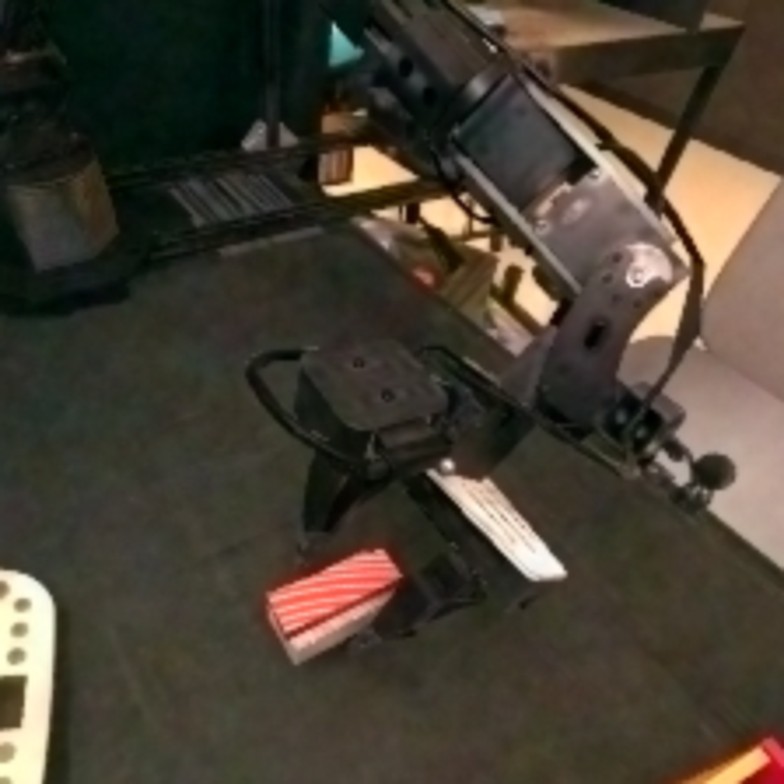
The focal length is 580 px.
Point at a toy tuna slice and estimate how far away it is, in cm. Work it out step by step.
Position in the image: (330, 593)
Endpoints: (276, 617), (395, 566)
Span in the image = √((395 - 276)² + (617 - 566)²) = 129 px
Actual span ≈ 7.5 cm
Depth = focal length · actual span / span in the image = 580 · 7.5 / 129 = 33.7 cm
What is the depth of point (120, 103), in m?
0.700
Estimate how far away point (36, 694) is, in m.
0.293
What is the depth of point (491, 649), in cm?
35.2
